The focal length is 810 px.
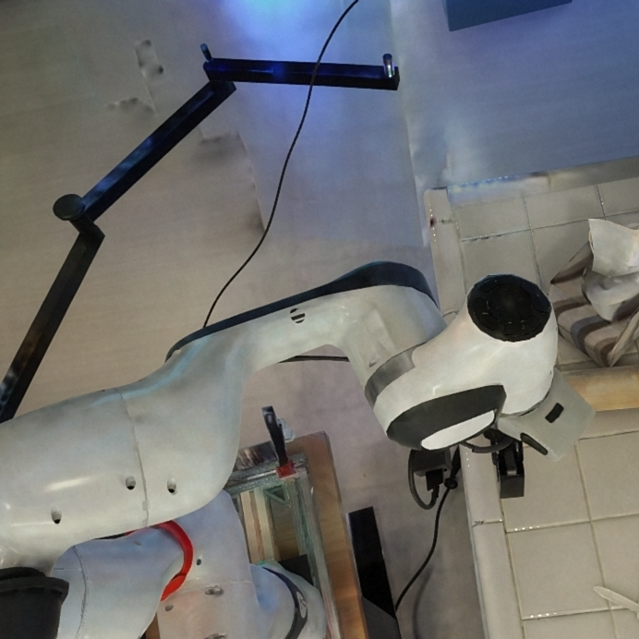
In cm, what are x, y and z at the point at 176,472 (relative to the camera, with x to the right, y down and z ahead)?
(-10.3, 11.1, 59.1)

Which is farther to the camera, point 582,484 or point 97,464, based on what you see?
point 582,484

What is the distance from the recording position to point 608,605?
3.248 ft

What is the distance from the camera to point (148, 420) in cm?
59.2

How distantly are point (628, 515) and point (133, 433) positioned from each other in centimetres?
71.8

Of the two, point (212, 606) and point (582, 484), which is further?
point (582, 484)

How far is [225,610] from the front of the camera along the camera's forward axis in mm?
853

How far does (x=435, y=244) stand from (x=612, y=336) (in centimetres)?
33.4

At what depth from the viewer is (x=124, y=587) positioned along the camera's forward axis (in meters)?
0.769

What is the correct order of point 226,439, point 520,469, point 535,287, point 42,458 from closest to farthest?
point 42,458 → point 226,439 → point 535,287 → point 520,469

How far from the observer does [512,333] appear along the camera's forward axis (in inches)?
25.58

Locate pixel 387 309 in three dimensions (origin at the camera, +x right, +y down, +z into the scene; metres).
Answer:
(0.060, -0.008, 0.718)

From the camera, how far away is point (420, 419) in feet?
2.221

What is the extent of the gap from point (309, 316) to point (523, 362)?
0.188 meters

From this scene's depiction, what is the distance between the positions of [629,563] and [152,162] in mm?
832

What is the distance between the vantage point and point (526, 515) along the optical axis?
105.6 centimetres

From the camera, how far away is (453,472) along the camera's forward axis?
1.997 m
